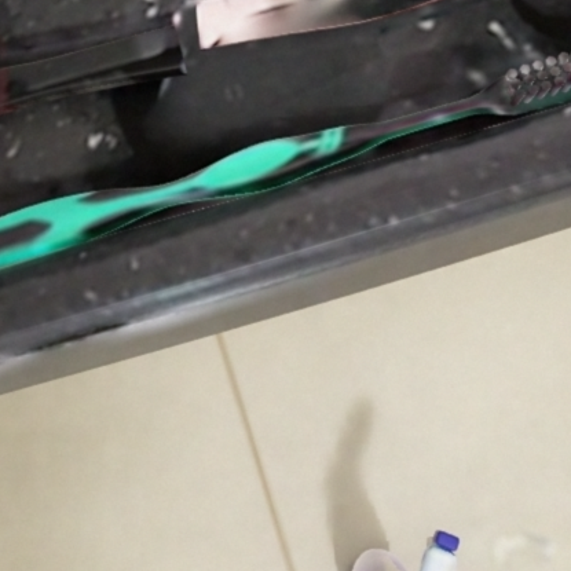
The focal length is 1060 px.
camera-to-knife near <275, 15> distance (mm) ... 318
point <69, 559> camera distance (mm) ... 1134
Euclidean distance the knife near <275, 15> to point <399, 304> (mm) ... 901
